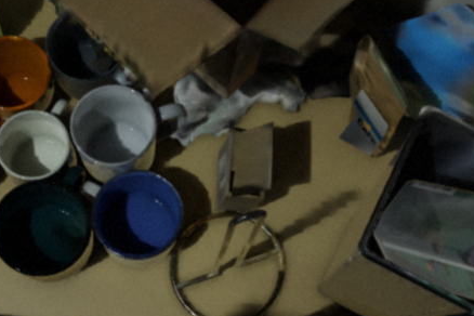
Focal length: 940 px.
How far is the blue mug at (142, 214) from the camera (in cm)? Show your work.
True size ~ 9.9 cm
Endpoints: (94, 230), (182, 202)
Size in the image = sqrt((182 - 94)**2 + (230 - 202)**2) = 92 px
Depth = focal length * true size / size in the image = 940 * 9.9 / 92 = 101.2 cm
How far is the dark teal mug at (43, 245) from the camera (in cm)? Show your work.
True size ~ 11.7 cm
Endpoints: (35, 180), (48, 282)
Size in the image = sqrt((48 - 35)**2 + (282 - 180)**2) = 103 px
Depth = focal length * true size / size in the image = 940 * 11.7 / 103 = 106.8 cm
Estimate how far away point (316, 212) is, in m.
1.139
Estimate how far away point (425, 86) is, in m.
1.075
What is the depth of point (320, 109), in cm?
117.2
